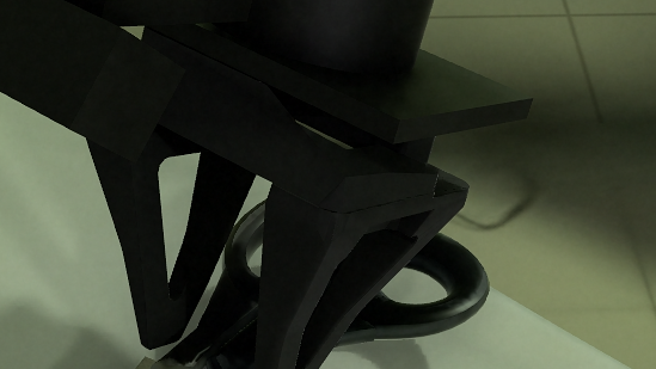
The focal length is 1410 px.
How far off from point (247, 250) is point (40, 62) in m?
0.160

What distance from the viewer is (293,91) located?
0.329 meters

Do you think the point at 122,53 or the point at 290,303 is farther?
the point at 290,303

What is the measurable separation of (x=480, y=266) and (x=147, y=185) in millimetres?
110

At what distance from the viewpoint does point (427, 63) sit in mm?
369

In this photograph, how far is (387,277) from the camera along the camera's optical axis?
1.255 feet

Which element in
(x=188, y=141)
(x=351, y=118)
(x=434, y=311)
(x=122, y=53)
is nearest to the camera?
(x=122, y=53)

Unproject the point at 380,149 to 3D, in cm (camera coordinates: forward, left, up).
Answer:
(36.6, -1.4, 0.9)

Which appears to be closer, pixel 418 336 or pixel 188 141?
pixel 188 141

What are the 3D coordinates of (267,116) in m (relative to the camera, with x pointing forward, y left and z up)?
(0.339, 0.015, 0.016)

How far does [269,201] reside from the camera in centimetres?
33.7

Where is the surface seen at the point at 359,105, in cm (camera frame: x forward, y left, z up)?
(31.9, -0.7, 1.8)

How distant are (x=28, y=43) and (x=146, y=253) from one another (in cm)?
11.1

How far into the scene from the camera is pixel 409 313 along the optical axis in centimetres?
40.7

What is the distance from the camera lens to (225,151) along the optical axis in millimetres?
343

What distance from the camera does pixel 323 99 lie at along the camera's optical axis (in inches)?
12.76

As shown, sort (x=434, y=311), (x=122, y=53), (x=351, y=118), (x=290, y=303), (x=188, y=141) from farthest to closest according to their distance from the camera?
(x=434, y=311) → (x=188, y=141) → (x=290, y=303) → (x=351, y=118) → (x=122, y=53)

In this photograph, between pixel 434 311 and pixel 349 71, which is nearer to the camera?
pixel 349 71

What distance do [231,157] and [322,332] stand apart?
0.216 feet

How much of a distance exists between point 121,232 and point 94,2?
10.8 centimetres

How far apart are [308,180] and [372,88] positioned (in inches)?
1.03

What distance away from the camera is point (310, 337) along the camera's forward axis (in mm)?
384

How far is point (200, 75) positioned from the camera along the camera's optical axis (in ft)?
1.137
